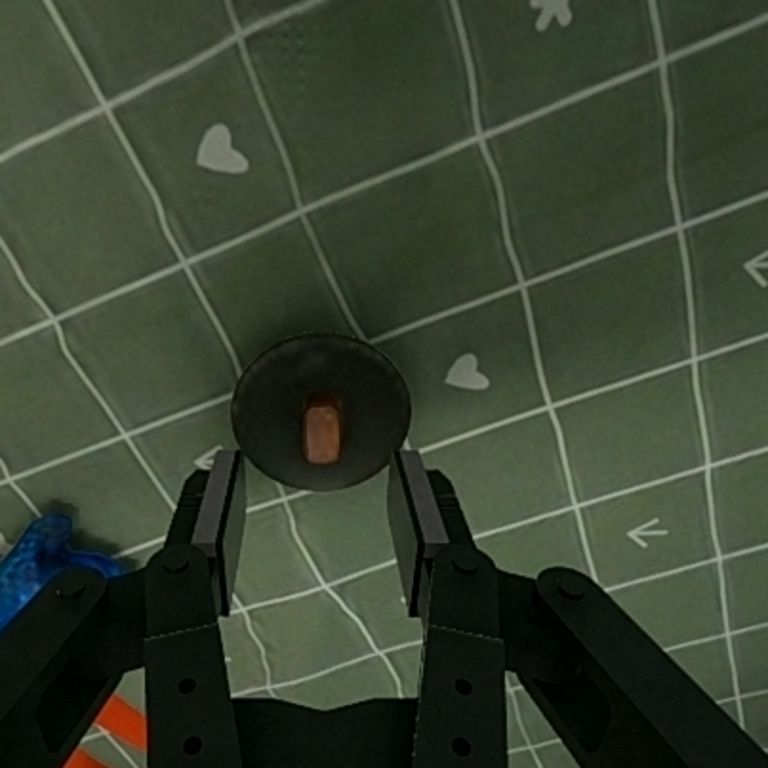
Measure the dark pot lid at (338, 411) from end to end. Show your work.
True size ≈ 5.8 cm
Edges: (230, 411), (411, 411)
Size in the image = 411 − 230 = 181 px
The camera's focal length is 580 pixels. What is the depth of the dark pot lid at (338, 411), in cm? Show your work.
Distance from the camera = focal length × true size ÷ size in the image = 580 × 5.8 ÷ 181 = 18.6 cm
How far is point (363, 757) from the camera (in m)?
0.083
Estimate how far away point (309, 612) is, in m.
0.250
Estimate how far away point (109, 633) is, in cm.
10.8
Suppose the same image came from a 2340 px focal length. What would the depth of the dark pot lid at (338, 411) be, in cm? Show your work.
Distance from the camera = focal length × true size ÷ size in the image = 2340 × 5.8 ÷ 181 = 75.0 cm
